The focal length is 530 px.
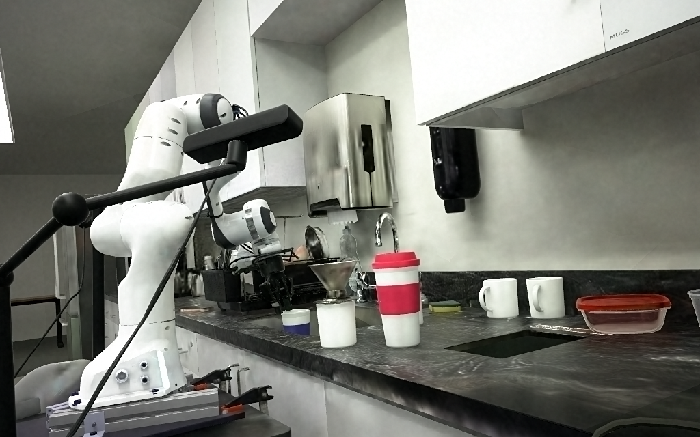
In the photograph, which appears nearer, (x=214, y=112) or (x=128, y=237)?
(x=128, y=237)

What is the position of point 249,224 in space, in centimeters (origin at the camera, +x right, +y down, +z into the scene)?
(-29.0, 1.7, 153.2)

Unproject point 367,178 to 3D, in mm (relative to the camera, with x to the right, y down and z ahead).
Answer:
(57, -131, 1744)

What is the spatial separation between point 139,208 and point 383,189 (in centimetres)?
87.9

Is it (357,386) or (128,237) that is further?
(128,237)

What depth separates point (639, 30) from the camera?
74.6cm

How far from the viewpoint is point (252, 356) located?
1.36 metres

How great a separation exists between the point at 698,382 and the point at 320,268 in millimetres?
647

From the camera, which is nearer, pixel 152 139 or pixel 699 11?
pixel 699 11

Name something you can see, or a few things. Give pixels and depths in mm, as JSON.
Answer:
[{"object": "white travel cup", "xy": [399, 325], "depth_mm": 1008}, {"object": "clear food container", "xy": [643, 325], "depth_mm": 943}, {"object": "utensil caddy", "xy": [229, 286], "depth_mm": 1779}, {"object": "silver metal coffee dripper", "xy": [333, 272], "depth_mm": 1063}, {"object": "white mug", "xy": [503, 290], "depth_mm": 1261}]

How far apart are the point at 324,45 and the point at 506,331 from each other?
1.51 meters

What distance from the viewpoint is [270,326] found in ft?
5.71

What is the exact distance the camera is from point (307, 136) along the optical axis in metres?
1.93

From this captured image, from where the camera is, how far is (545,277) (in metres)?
1.27

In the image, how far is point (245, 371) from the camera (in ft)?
4.63

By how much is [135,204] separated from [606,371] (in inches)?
36.39

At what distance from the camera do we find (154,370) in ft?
3.46

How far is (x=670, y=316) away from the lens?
103.3cm
